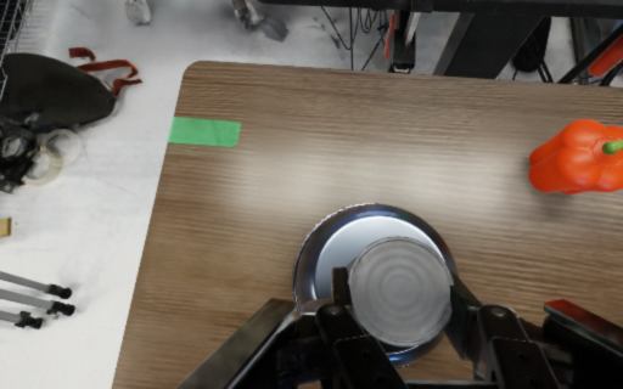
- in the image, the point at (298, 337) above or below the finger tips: below
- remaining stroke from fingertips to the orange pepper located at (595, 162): 7 centimeters
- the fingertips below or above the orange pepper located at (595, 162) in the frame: below
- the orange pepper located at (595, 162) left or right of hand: right
